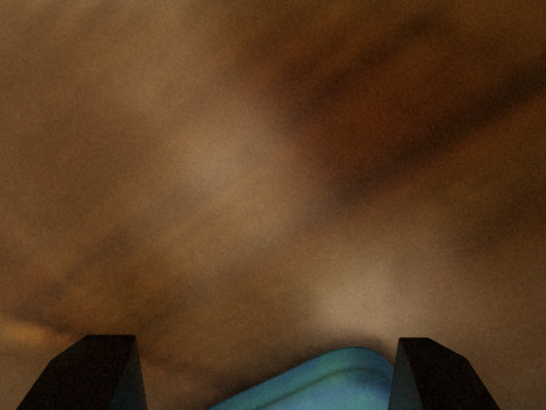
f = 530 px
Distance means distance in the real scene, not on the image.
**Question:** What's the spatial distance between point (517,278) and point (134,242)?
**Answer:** Approximately 8.4 centimetres.

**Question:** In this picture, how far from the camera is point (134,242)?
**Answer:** I'd say 11.4 centimetres.

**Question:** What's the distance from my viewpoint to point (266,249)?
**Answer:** It's roughly 11.5 centimetres from the lens.

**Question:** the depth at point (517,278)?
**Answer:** About 11.7 centimetres.

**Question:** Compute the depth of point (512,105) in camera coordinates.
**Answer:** 9.8 centimetres from the camera.

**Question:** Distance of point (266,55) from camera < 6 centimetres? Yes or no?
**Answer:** no

